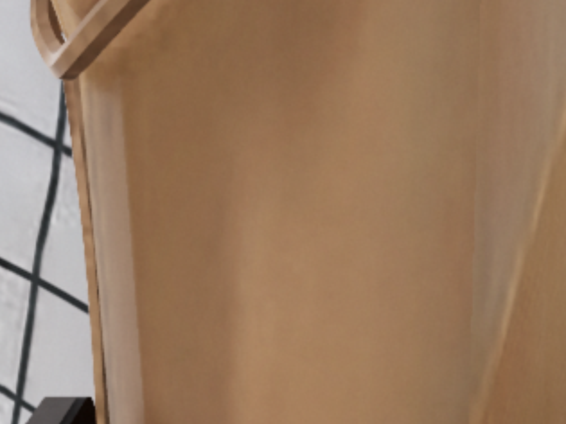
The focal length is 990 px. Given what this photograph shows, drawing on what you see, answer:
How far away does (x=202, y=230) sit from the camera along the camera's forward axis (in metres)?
0.144

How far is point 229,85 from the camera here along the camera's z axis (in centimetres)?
13.6

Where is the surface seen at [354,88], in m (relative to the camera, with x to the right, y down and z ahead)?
(0.009, -0.016, 0.127)

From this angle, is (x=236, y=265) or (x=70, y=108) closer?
(x=236, y=265)

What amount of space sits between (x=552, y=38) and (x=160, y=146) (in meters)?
0.061

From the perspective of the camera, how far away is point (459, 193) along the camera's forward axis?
127 millimetres

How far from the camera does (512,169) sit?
0.442ft

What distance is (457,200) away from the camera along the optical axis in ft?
0.416

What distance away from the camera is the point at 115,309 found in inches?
7.11

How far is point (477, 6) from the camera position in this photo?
4.87 inches

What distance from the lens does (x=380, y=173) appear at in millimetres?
128

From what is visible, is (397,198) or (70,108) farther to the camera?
(70,108)

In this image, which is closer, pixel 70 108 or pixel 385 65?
pixel 385 65

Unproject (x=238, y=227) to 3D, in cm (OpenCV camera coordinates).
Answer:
(-0.6, 0.2, 13.6)

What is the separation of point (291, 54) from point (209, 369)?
4.8 cm

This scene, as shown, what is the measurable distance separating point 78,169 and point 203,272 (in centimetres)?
5.5

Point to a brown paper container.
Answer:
[349,423]
